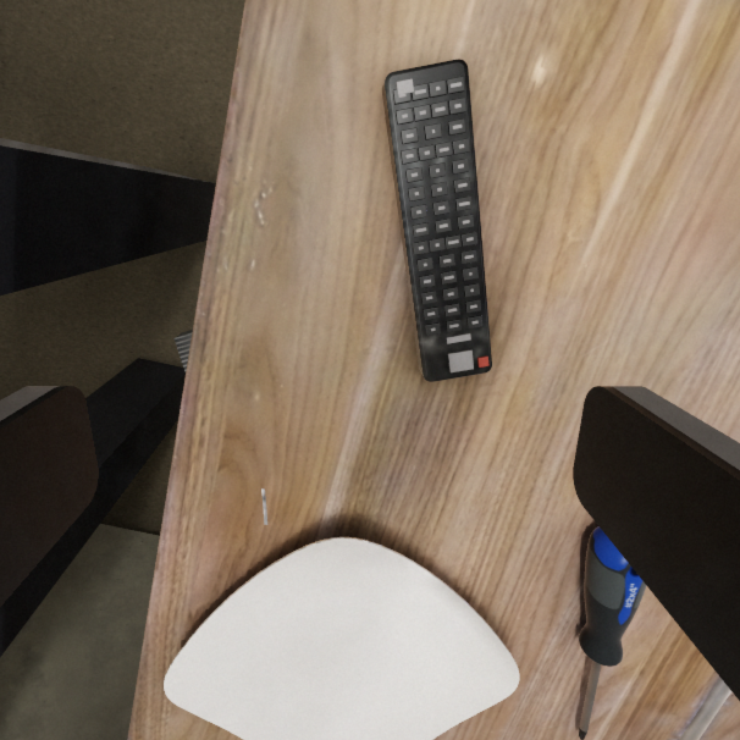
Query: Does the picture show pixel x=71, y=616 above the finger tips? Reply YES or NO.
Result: NO
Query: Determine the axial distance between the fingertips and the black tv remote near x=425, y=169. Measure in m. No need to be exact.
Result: 0.17
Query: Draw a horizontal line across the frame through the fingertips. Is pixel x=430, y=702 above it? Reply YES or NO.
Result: NO
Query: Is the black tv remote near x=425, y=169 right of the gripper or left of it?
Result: right
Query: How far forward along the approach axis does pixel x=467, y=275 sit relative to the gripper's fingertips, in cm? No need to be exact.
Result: 16
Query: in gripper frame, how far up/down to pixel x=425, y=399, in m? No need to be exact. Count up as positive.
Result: -0.08
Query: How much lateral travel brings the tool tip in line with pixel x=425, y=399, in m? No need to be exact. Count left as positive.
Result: -0.05
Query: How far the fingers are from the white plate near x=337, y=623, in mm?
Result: 317
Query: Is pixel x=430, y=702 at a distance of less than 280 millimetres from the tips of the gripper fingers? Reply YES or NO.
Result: NO
